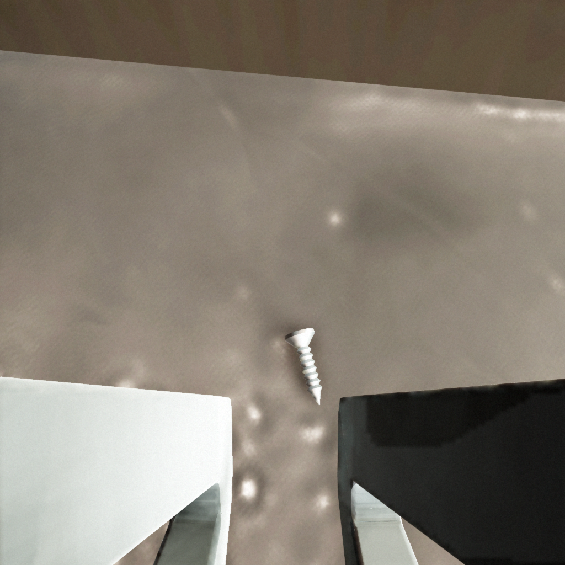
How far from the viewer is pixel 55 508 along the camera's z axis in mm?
23

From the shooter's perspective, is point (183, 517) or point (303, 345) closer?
point (183, 517)

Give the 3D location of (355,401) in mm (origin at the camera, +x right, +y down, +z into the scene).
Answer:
(8, 13, 61)

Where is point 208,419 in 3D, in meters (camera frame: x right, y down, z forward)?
(-0.008, 0.014, 0.057)

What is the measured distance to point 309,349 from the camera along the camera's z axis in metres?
0.12

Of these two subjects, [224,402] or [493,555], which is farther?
[224,402]

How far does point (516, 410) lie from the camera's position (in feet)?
0.08

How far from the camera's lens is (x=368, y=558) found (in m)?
0.06

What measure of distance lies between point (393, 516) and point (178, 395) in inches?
1.40

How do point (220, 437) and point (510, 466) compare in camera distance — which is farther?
point (220, 437)

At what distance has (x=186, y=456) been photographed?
0.05 meters

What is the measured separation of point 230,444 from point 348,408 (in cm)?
2.0

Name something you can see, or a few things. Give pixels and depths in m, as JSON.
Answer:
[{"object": "screw", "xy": [305, 357], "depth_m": 0.115}]

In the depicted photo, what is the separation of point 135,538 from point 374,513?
39mm

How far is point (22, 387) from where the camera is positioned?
2.0 cm

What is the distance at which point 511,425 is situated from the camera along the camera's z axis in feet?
0.08

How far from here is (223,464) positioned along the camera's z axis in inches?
2.67

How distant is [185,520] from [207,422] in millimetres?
17
